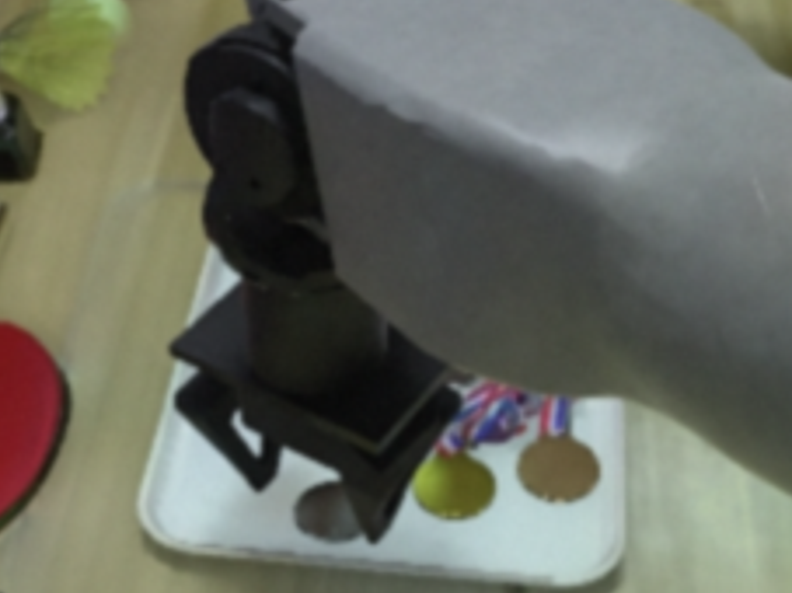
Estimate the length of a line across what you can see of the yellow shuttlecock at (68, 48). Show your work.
Real span ~ 7.0 cm
Edges: (14, 17), (111, 73)
Span in the image = sqrt((111 - 14)**2 + (73 - 17)**2) = 112 px
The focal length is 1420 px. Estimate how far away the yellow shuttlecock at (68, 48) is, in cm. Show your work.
Distance = focal length * real span / span in the image = 1420 * 7.0 / 112 = 88.8 cm
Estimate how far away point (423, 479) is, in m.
0.679
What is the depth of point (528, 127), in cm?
36.1
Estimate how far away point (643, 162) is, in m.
0.348
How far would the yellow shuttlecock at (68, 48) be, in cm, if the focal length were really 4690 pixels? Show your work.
Distance = focal length * real span / span in the image = 4690 * 7.0 / 112 = 293.1 cm
